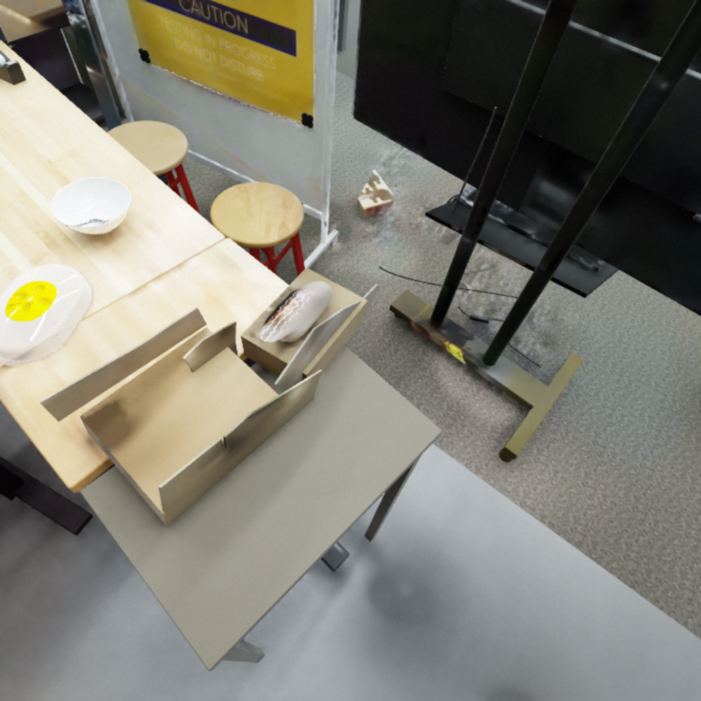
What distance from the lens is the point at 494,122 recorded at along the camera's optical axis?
4.917ft

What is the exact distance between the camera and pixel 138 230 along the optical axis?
3.874ft

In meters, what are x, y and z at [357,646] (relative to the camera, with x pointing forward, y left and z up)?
(1.540, -0.022, -0.948)

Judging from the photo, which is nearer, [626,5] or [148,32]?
[626,5]

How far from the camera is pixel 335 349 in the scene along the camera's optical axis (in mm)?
998

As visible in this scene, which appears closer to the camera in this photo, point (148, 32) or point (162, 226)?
point (162, 226)

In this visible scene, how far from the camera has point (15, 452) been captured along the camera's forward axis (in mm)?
1786

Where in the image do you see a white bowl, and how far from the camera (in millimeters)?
[107,192], 1177 millimeters

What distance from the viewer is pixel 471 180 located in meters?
1.682

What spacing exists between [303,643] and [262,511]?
0.949m

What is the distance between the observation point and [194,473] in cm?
75.3

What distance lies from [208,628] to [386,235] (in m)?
2.164

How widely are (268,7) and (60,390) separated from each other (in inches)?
61.26

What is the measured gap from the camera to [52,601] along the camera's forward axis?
1537mm

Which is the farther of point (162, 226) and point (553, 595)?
point (553, 595)

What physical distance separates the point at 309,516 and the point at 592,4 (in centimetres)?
133.3

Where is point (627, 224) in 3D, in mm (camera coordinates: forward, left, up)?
(1423, -819, 371)

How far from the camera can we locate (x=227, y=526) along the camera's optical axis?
2.705 feet

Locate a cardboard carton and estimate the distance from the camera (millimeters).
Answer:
(206, 380), 898 millimeters

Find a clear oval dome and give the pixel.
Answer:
[33,314]
